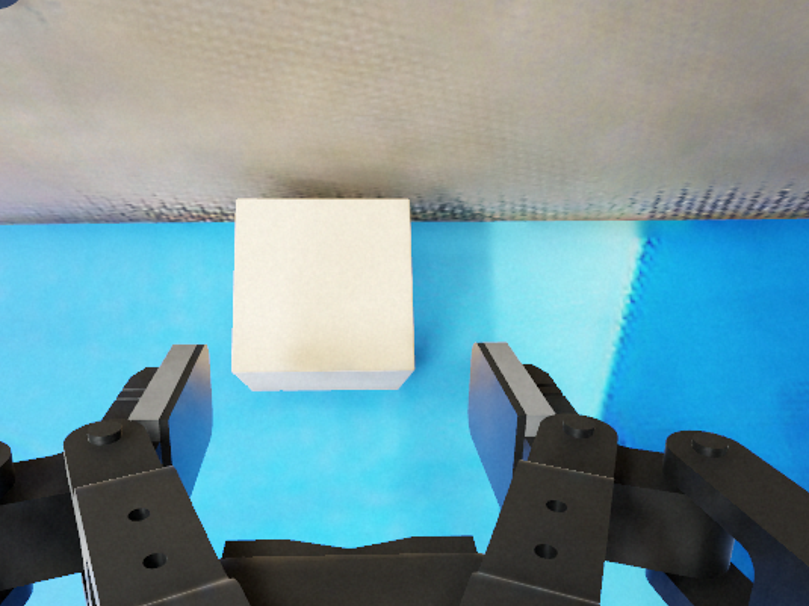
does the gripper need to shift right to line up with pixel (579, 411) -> yes
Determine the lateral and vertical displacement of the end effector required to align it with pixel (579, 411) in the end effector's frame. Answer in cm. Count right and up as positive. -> 8.0, -4.3
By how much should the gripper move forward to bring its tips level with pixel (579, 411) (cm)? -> 7.0
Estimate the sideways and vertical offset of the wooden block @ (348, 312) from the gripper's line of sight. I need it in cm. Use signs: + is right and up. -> 0.3, 0.3
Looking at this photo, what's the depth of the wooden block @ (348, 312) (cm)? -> 19.3
